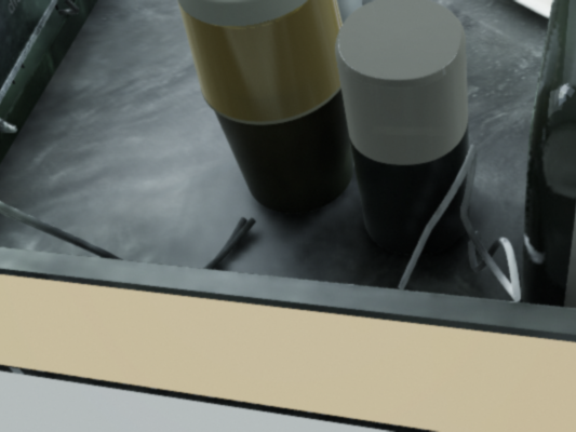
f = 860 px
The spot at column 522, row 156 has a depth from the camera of sixty-eight centimetres.
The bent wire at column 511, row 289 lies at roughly fifty-four centimetres from the camera.
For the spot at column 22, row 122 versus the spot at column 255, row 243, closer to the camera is the spot at column 255, row 243.
